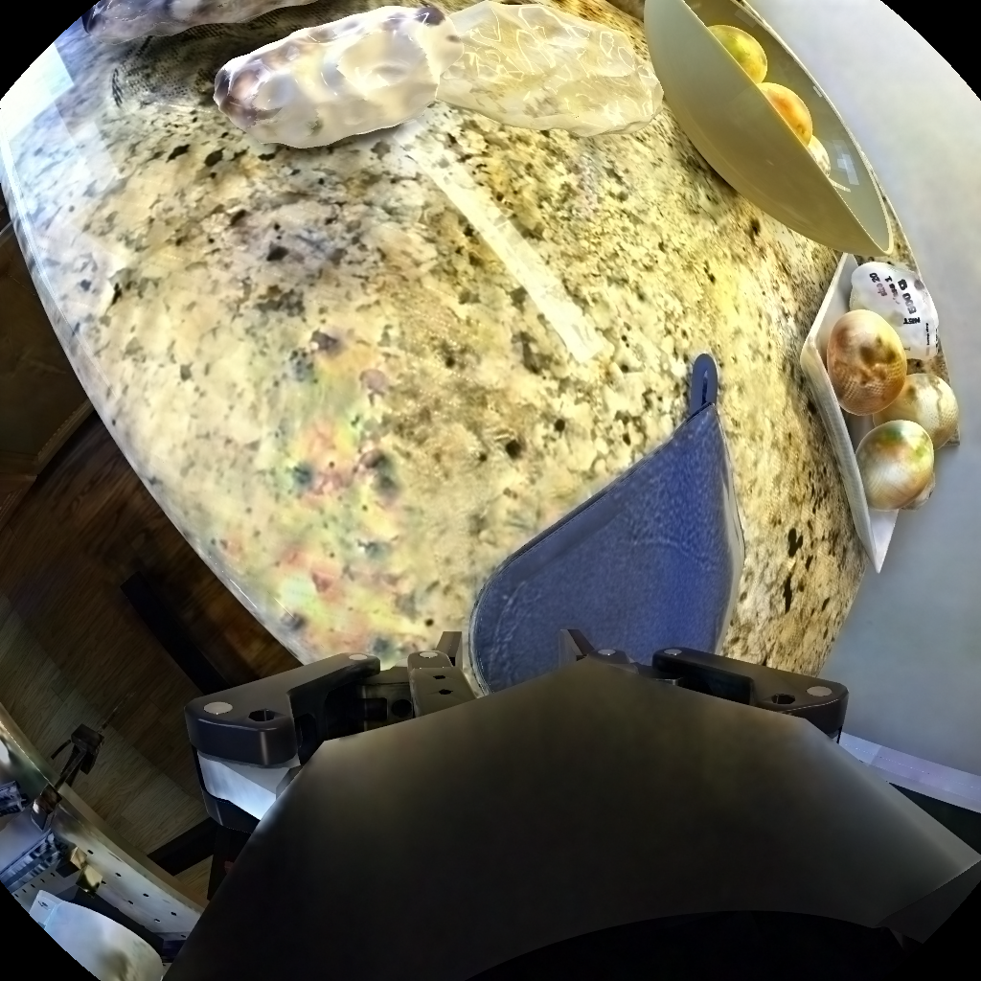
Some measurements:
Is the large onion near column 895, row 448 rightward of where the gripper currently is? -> yes
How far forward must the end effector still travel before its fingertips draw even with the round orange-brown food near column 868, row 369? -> 6.3 cm
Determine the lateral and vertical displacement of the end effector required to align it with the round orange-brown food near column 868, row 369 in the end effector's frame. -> right 28.8 cm and up 16.6 cm
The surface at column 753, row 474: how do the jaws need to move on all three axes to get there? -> right 16.8 cm, up 8.3 cm and forward 8.6 cm
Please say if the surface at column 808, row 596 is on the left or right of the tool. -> right
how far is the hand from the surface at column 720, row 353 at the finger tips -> 22.2 cm
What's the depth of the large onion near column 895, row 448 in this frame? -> 24.8 cm
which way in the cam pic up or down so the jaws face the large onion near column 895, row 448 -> up
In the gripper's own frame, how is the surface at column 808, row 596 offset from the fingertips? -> right 26.3 cm, down 1.3 cm and forward 13.5 cm
